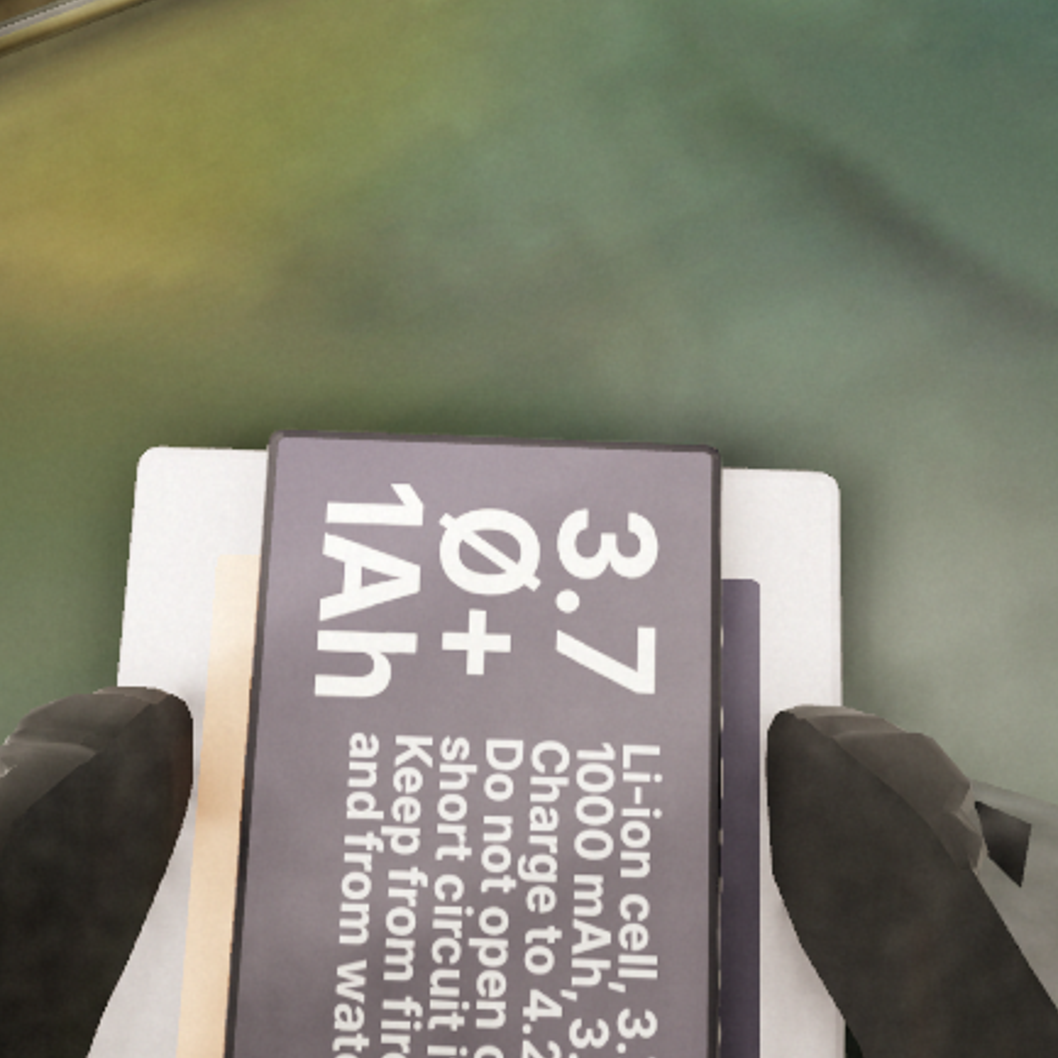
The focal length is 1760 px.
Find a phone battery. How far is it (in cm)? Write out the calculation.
Position in the image: (465, 868)
Edges: (240, 841), (720, 859)
Size in pixels = √((720 − 240)² + (859 − 841)²) = 480 px
Real size ≈ 3.2 cm
Distance from the camera = focal length × real size ÷ size in pixels = 1760 × 3.2 ÷ 480 = 11.7 cm
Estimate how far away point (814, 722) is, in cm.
11.4
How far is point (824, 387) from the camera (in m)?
0.140
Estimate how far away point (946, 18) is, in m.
0.148
